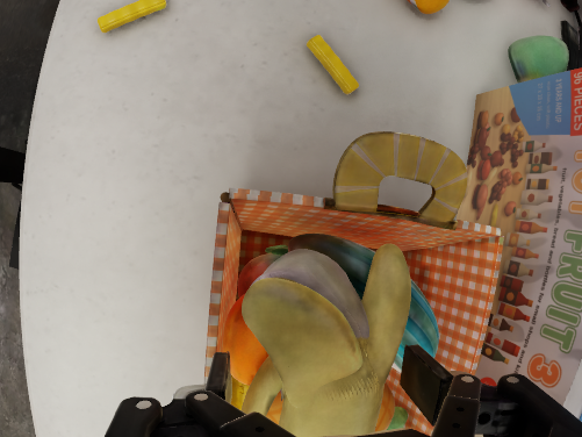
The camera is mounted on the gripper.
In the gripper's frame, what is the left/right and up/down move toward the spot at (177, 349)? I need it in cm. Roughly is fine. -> left 9 and down 4
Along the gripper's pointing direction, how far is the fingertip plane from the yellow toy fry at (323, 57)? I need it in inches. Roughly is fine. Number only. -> 4
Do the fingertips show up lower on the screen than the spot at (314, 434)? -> no
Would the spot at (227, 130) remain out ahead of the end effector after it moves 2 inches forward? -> yes
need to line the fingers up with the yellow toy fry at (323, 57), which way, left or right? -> right
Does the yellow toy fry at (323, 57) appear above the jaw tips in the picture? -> yes
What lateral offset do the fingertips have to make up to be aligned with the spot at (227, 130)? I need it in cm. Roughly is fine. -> left 5
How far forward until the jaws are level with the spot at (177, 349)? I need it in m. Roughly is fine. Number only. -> 0.10
